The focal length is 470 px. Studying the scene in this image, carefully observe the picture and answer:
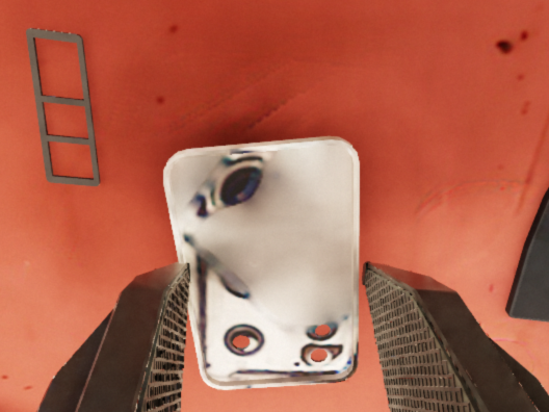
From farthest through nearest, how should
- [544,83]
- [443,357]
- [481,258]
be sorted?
[481,258], [544,83], [443,357]

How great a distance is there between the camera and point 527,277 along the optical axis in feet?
0.457

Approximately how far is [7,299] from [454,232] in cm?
13.4

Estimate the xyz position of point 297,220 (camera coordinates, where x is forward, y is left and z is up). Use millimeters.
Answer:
(101, -5, -3)

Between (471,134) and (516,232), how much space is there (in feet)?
0.112

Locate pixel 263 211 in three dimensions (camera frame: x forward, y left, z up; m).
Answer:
(0.099, 0.002, -0.001)

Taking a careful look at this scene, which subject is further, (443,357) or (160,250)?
(160,250)

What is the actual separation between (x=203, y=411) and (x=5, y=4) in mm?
135

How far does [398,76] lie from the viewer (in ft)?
0.381

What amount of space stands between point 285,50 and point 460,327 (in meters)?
0.074

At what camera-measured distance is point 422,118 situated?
0.121 meters

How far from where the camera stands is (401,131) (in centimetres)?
12.2

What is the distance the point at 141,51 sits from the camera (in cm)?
11.0

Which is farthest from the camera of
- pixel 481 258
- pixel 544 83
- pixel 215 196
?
pixel 481 258

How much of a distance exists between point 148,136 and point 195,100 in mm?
16

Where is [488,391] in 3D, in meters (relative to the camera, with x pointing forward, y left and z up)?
(0.058, -0.026, -0.023)

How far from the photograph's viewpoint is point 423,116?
0.395 ft

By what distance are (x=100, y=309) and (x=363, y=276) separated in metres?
0.083

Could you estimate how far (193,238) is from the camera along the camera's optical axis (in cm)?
10.1

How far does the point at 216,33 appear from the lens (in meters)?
0.110

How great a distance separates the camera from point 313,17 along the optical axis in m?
0.109

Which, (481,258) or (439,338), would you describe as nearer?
(439,338)
